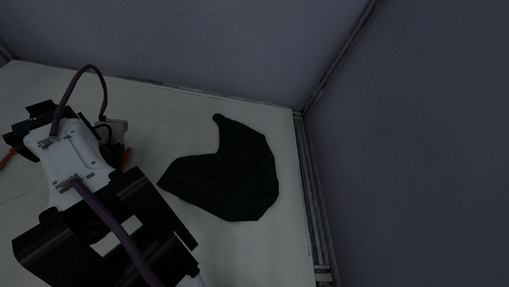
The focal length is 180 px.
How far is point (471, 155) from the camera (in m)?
0.305
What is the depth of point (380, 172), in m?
0.473
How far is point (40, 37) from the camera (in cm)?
64.6
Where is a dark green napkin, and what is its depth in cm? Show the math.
Location: (243, 151)
Endpoints: (206, 211), (249, 127)
Apparent span = √((249 - 206)² + (211 - 127)²) = 94 px
True span ≈ 33.9 cm
Distance = focal length × true span / apparent span = 180 × 33.9 / 94 = 64.9 cm
